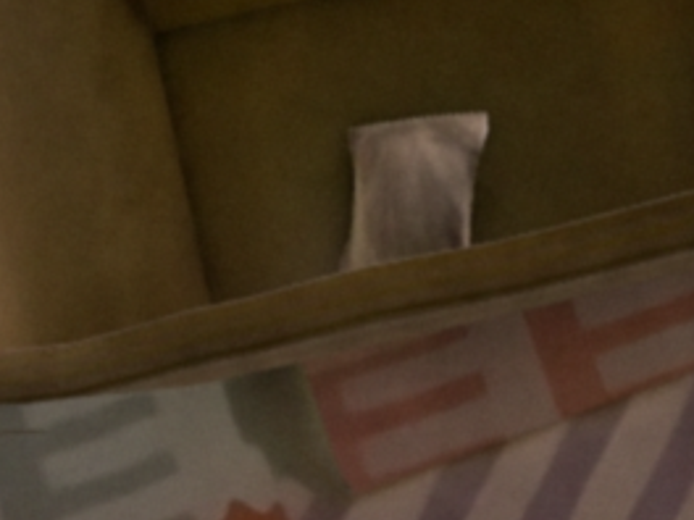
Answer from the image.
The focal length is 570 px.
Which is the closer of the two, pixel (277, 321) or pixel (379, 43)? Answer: Pixel (277, 321).
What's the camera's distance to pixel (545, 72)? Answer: 8.8 in.
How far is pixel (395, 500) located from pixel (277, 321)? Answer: 6.5 in.
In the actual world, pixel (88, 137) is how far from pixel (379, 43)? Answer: 4.9 in.
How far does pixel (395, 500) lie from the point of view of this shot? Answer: 8.0 in.
